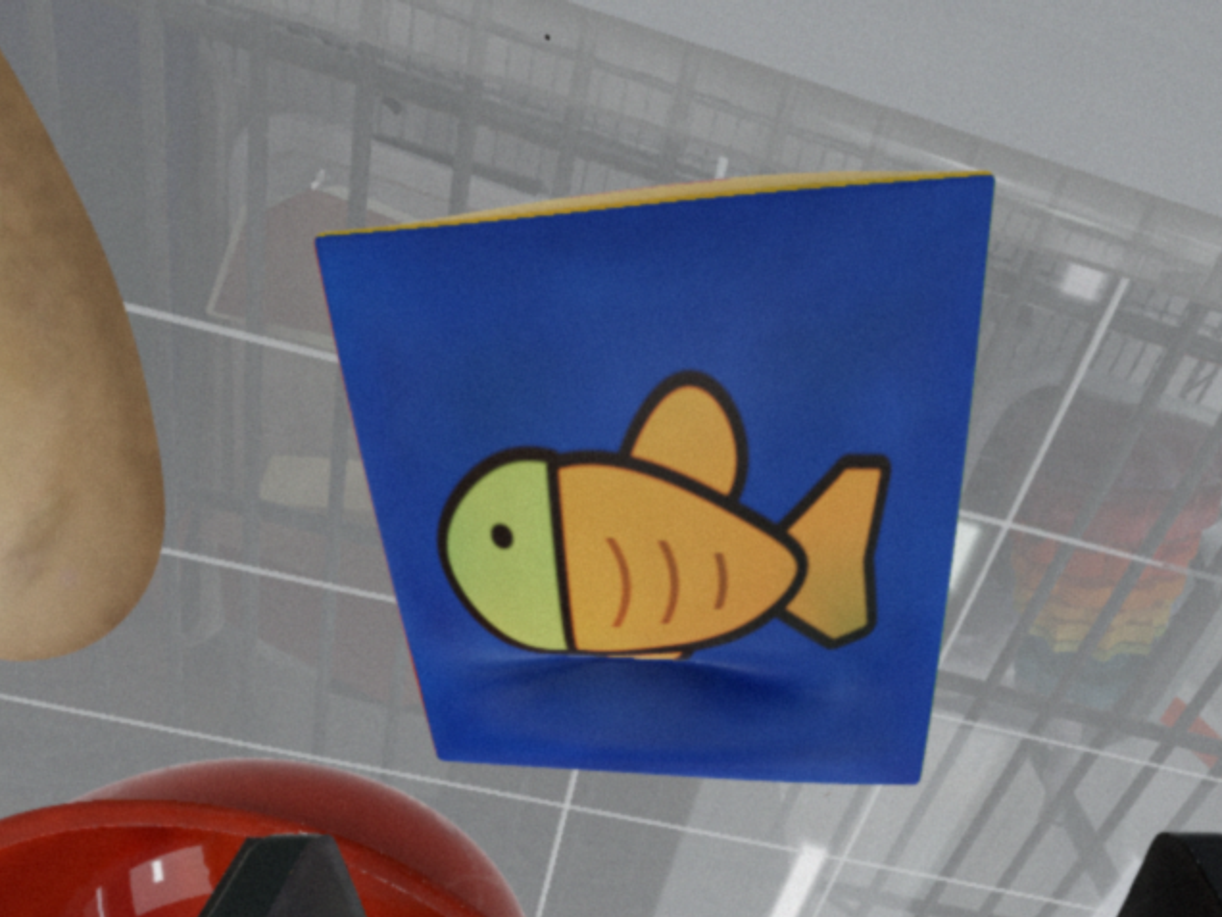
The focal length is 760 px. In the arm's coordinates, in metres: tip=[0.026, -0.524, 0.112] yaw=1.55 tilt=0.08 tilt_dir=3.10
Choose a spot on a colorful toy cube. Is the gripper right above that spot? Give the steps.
Colorful toy cube: at (659, 523)
Where the gripper would land: (737, 686)
Offset right in the image ≈ -0.011 m
Offset up in the image ≈ 0.032 m
Image right, in the arm's axes = (cos(yaw), sin(yaw)) = (cos(1.55), sin(1.55)) = (0.021, 1.000)
Image up, in the arm's axes = (-sin(yaw), cos(yaw)) = (-1.000, 0.021)
Move = offset right · image right + offset up · image up = -0.011 · (0.021, 1.000) + 0.032 · (-1.000, 0.021) = (-0.032, -0.010) m
New position = tip + move = (0.026, -0.524) + (-0.032, -0.010) = (-0.006, -0.534) m
Distance to move = √((-0.032)² + (-0.010)²) = 0.034 m
Lined up (within 0.02 m)? 0.034 ≥ 0.02, so no
